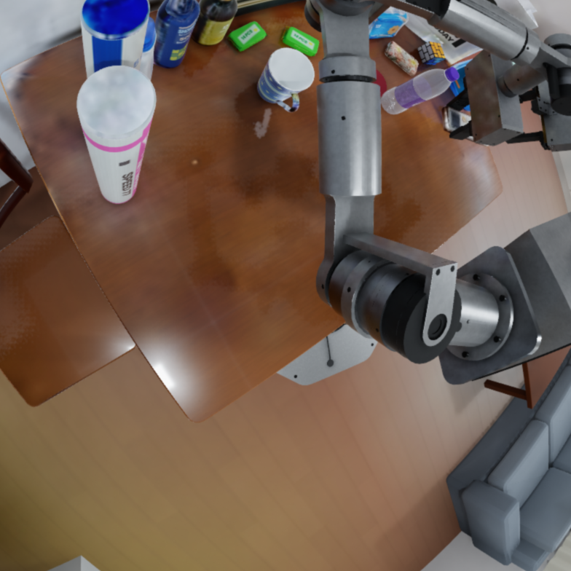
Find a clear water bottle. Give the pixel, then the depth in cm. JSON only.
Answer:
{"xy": [424, 83], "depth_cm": 68.8}

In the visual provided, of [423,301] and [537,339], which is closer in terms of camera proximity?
[423,301]

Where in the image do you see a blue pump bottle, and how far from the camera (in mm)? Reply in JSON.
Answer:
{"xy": [173, 12], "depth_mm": 457}

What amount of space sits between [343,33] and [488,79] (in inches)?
11.50

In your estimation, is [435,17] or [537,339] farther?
[537,339]

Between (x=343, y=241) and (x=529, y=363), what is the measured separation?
2.048 m

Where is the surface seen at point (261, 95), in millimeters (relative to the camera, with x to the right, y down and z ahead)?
(-45, -389, 694)

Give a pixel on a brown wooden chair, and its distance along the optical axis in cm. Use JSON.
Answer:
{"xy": [17, 290], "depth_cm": 80.3}

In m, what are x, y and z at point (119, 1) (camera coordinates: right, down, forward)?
(-0.148, -0.258, 0.244)

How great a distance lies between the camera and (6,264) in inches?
30.85

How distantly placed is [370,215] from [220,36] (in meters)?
0.523

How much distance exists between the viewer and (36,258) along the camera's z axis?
0.820 metres

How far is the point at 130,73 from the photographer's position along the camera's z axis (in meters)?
0.257

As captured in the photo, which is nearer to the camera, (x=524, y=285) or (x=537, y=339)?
(x=537, y=339)

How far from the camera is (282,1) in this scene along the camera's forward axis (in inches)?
27.06

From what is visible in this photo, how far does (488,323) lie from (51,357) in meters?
0.994

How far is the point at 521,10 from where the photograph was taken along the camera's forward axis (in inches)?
24.71

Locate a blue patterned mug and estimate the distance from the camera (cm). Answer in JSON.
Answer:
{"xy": [287, 71], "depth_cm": 68.3}

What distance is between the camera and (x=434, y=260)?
0.292 metres

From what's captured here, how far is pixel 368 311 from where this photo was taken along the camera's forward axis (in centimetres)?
32.4

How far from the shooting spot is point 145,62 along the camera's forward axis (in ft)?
1.504
